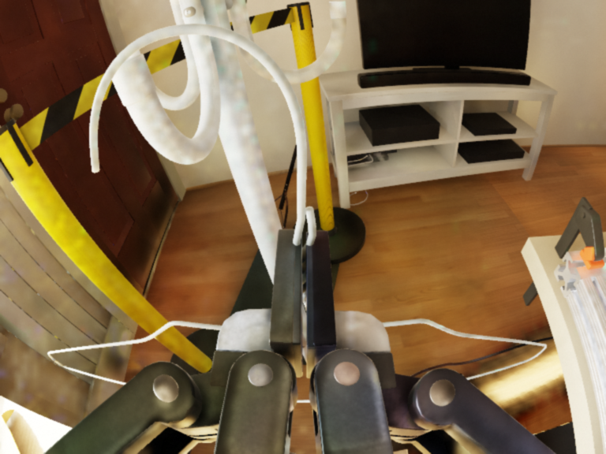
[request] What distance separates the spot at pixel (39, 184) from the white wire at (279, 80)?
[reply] About 0.540 m, straight-line.
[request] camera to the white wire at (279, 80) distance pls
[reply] Approximately 0.048 m.
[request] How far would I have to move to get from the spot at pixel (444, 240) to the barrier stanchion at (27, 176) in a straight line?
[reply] 1.466 m
